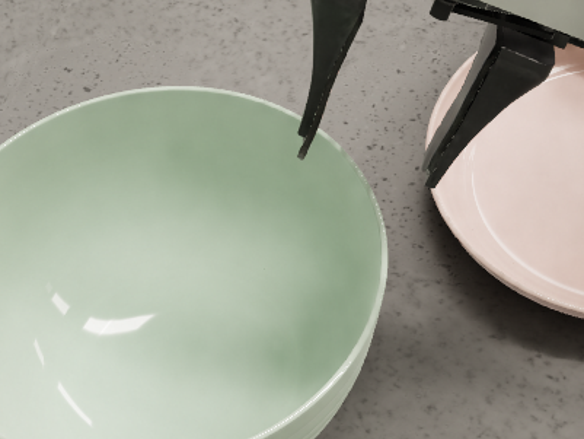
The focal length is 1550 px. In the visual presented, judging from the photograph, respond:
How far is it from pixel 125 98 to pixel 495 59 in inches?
7.40

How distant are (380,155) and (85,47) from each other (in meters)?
0.177

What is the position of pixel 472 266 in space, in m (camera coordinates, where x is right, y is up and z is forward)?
(0.083, -0.021, 0.718)

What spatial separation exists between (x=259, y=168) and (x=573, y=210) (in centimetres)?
15.2

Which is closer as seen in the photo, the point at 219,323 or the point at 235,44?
the point at 219,323

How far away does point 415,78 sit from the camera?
0.794 metres

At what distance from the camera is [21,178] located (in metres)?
0.673

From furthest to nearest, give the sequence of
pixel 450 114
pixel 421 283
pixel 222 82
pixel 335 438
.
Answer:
pixel 222 82 > pixel 421 283 > pixel 335 438 > pixel 450 114

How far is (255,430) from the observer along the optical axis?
2.164 feet

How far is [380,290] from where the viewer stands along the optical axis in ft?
1.959

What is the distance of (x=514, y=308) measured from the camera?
70.2 centimetres

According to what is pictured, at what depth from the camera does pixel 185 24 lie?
0.832 meters

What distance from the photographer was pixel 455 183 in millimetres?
735

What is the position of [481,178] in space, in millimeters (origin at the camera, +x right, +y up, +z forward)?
(90, 19, 743)

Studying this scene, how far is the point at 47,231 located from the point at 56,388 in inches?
2.79

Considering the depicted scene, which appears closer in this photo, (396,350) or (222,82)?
(396,350)

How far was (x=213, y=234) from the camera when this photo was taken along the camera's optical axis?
2.326ft
